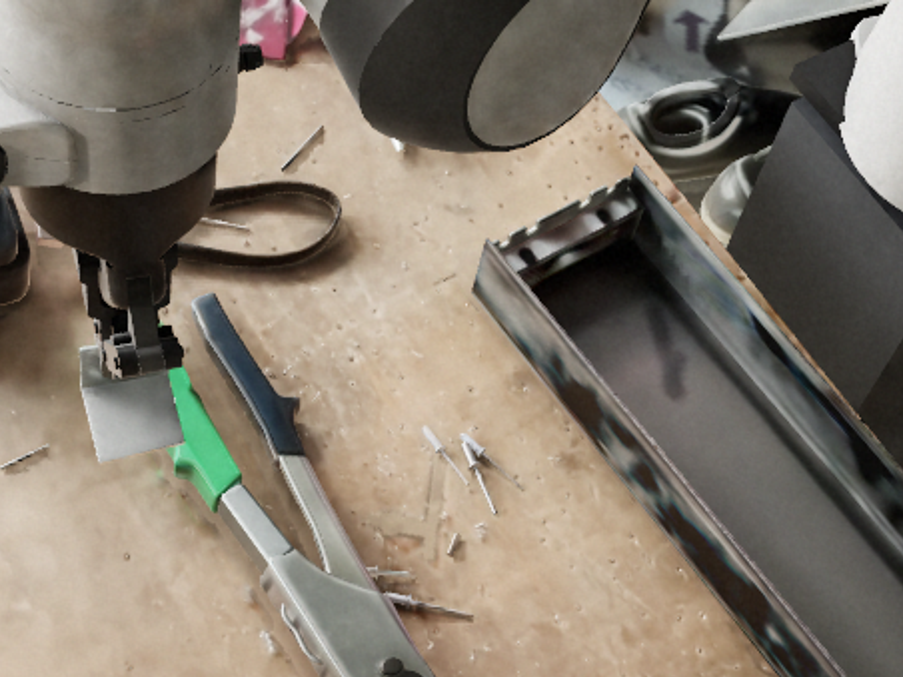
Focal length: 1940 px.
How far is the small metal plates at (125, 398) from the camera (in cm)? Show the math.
Real size ≈ 3.9 cm
Edges: (86, 407), (171, 388)
Size in the image = √((171 − 86)² + (407 − 388)²) = 87 px
Distance from the camera = focal length × real size / size in the image = 1940 × 3.9 / 87 = 87.0 cm
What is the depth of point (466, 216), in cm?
106.8
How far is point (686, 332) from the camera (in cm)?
104.3
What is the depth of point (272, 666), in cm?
92.2
